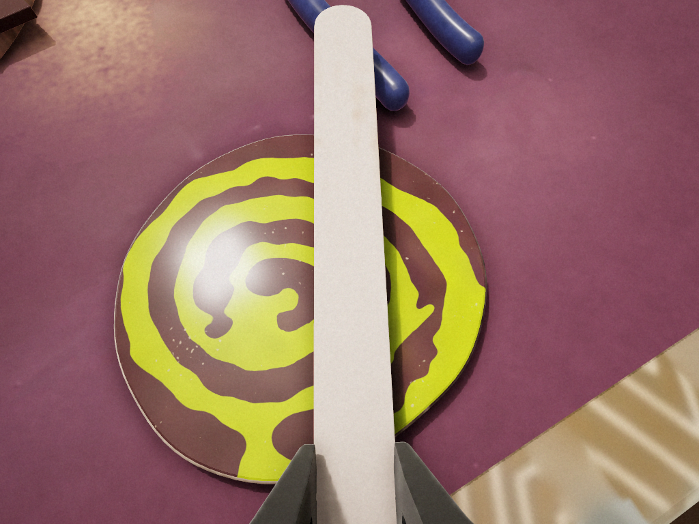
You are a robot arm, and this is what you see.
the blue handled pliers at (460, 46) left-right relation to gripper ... Right
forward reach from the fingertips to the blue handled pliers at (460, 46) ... 11 cm
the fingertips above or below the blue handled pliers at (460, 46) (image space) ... Below
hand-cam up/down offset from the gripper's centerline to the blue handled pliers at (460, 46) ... Up by 10 cm
